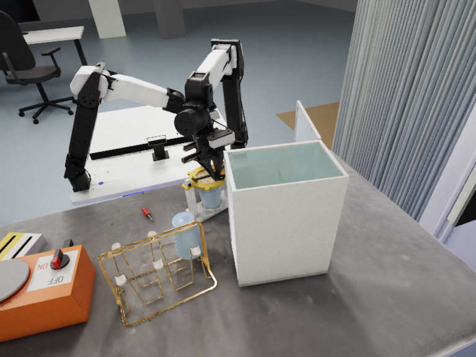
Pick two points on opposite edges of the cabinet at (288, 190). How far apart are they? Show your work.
True size ≈ 25.3 cm
Edges: (227, 200), (348, 181)
Apparent size = √((348 − 227)² + (200 − 181)²) = 122 px
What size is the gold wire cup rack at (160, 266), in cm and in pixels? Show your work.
True size ≈ 23.5 cm
Edges: (111, 290), (206, 249)
Apparent size = √((206 − 111)² + (290 − 249)²) = 103 px
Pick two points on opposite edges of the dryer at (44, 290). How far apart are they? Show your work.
True size ≈ 17.6 cm
Edges: (37, 253), (53, 329)
Apparent size = √((53 − 37)² + (329 − 253)²) = 78 px
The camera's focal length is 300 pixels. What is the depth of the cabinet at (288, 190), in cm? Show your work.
Distance = focal length × true size ÷ apparent size = 300 × 25.3 ÷ 122 = 62.2 cm
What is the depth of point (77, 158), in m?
0.979
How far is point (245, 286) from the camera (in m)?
0.731
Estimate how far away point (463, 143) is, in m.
1.350
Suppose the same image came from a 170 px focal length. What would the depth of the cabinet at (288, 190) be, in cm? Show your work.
Distance = focal length × true size ÷ apparent size = 170 × 25.3 ÷ 122 = 35.3 cm
